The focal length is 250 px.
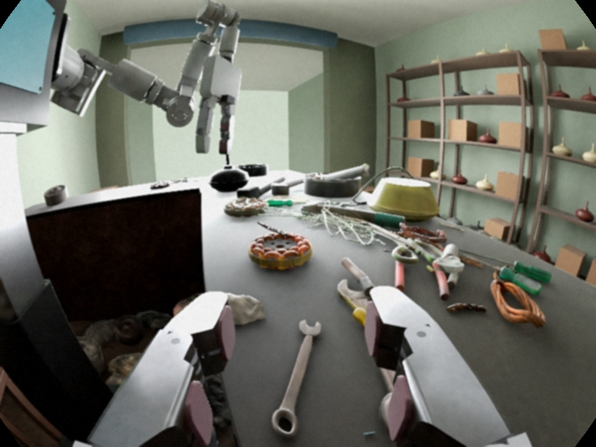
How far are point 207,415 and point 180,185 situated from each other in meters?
1.459

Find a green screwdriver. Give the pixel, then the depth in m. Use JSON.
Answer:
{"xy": [521, 268], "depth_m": 0.309}

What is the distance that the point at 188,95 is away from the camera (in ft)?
1.929

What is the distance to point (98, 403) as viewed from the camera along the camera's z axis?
0.284m

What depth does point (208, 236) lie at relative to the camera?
20.76 inches

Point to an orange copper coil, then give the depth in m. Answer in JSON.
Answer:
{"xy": [510, 314], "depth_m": 0.209}

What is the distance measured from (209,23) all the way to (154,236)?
1077 mm

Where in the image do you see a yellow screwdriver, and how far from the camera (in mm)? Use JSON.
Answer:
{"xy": [357, 313], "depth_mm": 249}

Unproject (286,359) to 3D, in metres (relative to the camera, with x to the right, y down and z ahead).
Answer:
(-0.011, 0.130, 0.210)

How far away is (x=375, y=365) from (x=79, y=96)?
0.871 m

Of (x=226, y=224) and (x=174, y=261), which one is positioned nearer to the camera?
(x=226, y=224)

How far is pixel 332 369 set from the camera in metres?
0.197

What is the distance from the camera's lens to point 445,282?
0.988 feet

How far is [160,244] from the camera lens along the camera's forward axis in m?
1.217

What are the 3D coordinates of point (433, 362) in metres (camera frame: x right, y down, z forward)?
(0.056, 0.058, 0.080)

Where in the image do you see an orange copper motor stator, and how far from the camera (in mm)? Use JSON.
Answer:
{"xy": [279, 256], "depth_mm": 377}

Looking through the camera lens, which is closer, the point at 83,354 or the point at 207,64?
the point at 83,354

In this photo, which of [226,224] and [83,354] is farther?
[226,224]

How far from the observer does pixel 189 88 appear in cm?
64.6

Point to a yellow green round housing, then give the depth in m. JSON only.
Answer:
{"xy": [406, 197], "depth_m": 0.585}

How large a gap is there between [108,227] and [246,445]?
4.555ft

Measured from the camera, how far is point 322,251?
45.2cm
